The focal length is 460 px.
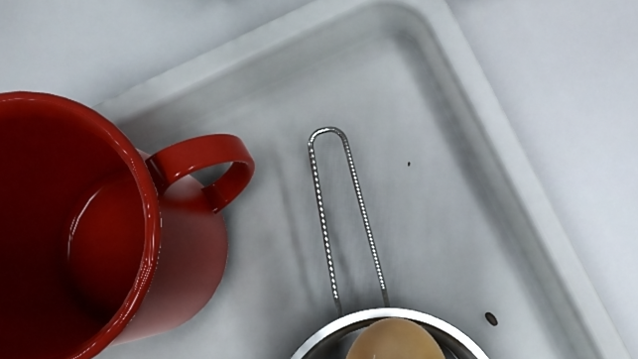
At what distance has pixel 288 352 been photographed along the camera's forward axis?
209 mm

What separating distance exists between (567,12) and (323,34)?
12.5 cm

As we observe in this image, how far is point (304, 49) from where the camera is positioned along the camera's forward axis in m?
0.22

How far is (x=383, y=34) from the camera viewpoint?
0.23 m

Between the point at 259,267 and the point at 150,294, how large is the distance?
0.07 metres

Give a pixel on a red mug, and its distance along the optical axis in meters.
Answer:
[128,247], 0.230 meters

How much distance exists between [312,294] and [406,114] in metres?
0.10

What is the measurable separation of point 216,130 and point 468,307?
14.9cm

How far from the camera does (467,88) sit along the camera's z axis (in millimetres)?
196

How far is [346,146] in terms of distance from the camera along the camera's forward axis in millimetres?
188

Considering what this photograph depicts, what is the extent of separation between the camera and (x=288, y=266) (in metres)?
0.22

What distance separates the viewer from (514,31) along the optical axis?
230 millimetres

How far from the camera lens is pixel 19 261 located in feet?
0.68

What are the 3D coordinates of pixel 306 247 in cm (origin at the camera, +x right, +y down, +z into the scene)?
(-0.4, 3.3, 21.8)

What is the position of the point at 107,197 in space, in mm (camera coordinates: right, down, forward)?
(-98, 11, 236)
